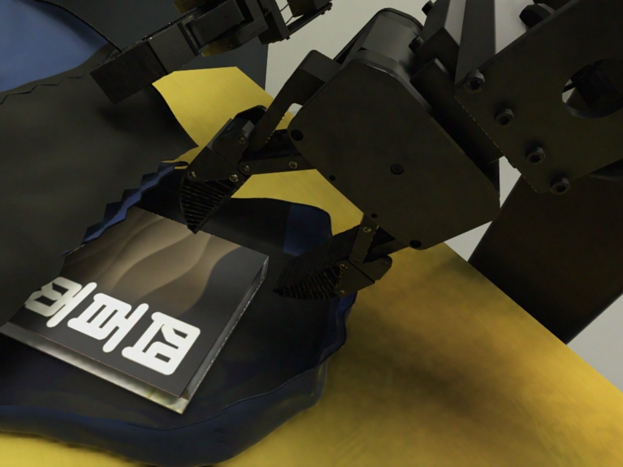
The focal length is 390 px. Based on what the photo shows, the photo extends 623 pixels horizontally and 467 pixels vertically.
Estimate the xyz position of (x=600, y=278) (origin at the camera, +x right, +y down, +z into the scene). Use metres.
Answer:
(0.294, 0.046, 0.393)

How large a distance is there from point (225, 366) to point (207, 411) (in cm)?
3.8

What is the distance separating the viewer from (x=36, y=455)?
10.38 inches

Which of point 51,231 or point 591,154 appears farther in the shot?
point 51,231

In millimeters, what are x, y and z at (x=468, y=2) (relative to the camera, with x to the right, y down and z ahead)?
(56, -83, 138)

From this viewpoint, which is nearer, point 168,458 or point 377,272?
point 377,272

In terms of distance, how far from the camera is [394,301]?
41.4cm

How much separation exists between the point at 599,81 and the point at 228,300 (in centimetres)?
29.6

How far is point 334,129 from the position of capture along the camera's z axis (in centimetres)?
13.9

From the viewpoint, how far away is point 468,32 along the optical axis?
0.116m

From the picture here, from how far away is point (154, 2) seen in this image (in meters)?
1.252

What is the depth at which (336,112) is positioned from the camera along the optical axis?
0.440 ft

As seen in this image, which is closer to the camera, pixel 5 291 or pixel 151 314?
pixel 5 291

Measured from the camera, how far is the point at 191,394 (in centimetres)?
30.0

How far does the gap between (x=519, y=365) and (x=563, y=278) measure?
117 mm

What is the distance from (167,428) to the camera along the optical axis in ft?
0.749

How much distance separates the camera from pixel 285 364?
0.335m

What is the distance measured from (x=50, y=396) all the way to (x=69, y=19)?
1.009 feet

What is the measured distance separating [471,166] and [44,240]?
0.887ft

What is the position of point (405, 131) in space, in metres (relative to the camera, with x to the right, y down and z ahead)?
(0.032, -0.035, 0.131)

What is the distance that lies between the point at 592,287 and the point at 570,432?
0.491ft

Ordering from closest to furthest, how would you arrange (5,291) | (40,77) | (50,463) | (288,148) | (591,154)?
(591,154) < (288,148) < (5,291) < (50,463) < (40,77)

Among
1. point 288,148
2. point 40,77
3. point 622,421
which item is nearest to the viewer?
point 288,148
